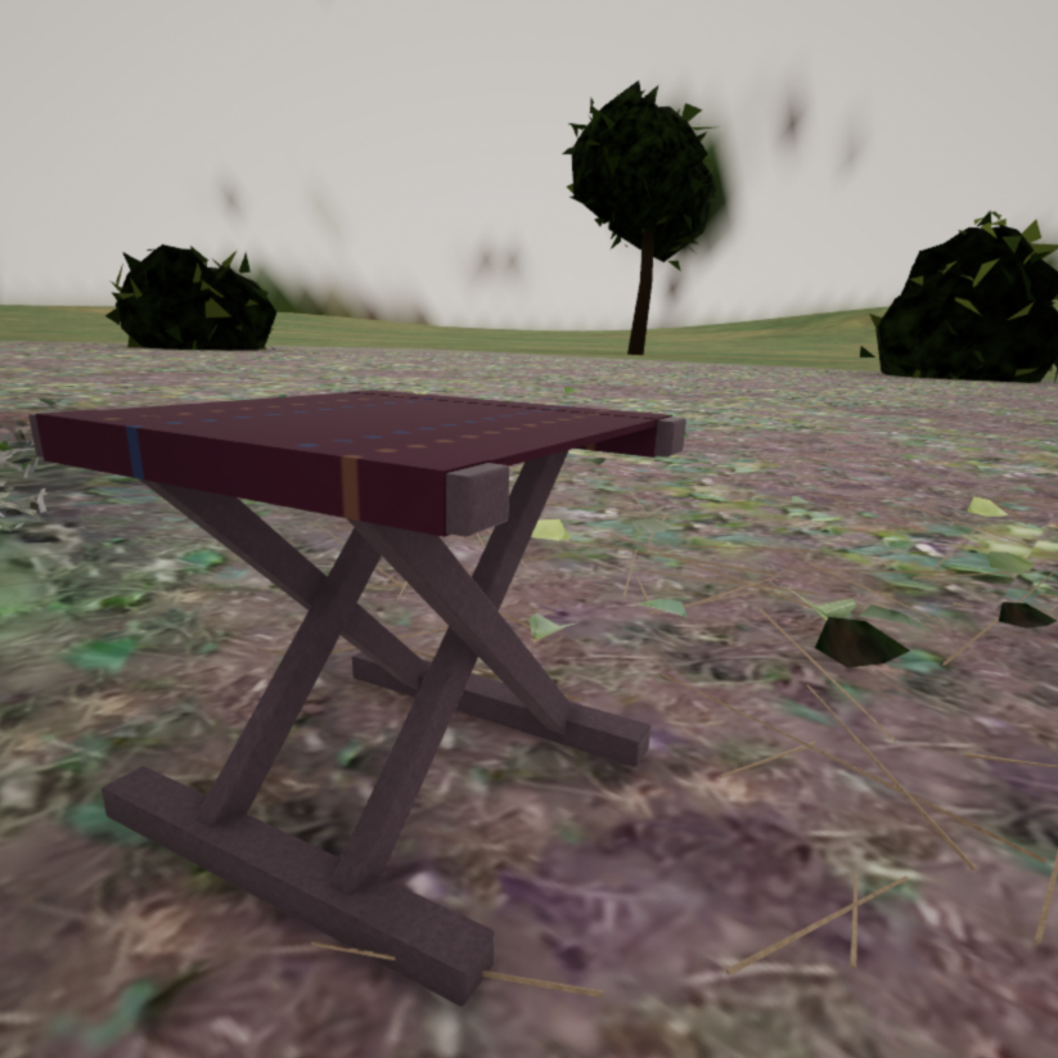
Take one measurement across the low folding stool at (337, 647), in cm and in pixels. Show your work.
Actual size ≈ 30.1 cm
Edge pixels: (314, 927), (359, 390)
Apparent size = √((359 − 314)² + (927 − 390)²) = 539 px
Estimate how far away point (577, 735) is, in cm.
52.2
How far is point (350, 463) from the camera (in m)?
0.260
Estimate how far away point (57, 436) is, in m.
0.345
